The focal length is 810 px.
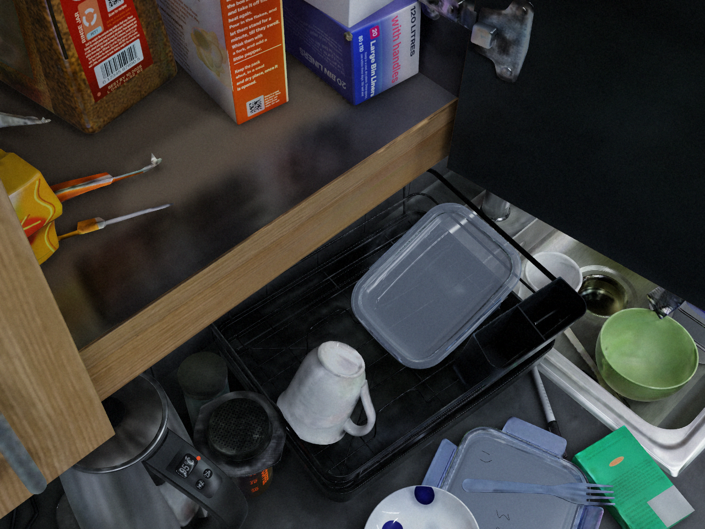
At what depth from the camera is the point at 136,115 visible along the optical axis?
577mm

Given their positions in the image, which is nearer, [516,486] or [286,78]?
[286,78]

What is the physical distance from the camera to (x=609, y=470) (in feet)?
3.290

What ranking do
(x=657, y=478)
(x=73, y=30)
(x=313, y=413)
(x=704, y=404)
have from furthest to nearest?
(x=704, y=404), (x=657, y=478), (x=313, y=413), (x=73, y=30)

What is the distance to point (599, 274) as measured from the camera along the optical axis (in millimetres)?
1387

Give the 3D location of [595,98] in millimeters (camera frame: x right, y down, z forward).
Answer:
(151, -103, 504)

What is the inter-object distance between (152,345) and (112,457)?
0.309 metres

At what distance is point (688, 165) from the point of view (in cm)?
49.2

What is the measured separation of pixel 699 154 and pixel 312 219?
24.7 cm

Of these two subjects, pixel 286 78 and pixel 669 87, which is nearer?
pixel 669 87

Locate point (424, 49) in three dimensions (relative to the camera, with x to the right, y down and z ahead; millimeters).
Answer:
(53, -158, 598)

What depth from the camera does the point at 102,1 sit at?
0.517 meters

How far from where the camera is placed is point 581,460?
3.316ft

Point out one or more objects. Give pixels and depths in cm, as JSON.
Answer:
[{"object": "translucent container", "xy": [461, 253], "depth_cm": 105.5}, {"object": "green bowl", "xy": [637, 343], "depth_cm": 127.4}, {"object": "white mug", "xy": [326, 388], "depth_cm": 91.7}]

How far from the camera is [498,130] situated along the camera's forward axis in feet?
1.884

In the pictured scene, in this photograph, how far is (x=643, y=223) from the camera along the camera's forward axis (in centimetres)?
54.4

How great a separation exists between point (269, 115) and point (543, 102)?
0.192 m

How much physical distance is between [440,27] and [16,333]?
0.356 meters
